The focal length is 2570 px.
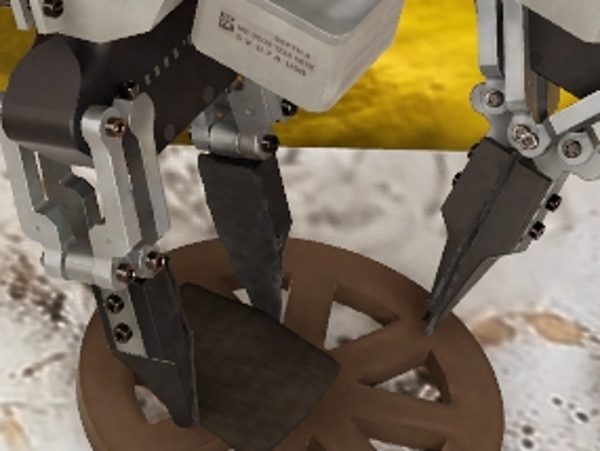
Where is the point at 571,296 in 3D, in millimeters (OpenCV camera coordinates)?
(88, 23, 837)

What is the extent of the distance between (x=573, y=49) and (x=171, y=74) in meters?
0.139

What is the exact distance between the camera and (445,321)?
80.5cm

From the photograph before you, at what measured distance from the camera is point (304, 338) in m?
0.788

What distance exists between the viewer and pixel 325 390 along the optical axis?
0.753 meters

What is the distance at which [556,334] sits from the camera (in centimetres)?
82.3

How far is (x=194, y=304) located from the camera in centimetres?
76.6

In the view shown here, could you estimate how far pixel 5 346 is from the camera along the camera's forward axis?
0.773 metres

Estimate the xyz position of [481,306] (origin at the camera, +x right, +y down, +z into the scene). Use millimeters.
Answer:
(58, 26, 825)

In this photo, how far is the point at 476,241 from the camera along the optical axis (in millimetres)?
783

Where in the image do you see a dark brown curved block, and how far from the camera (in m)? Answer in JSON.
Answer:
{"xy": [238, 348], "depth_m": 0.752}

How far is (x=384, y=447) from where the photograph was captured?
77.3cm

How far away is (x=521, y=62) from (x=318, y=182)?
0.361 feet

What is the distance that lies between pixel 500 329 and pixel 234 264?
10.3 centimetres

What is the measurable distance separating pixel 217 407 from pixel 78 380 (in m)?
0.047

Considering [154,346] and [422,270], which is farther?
[422,270]
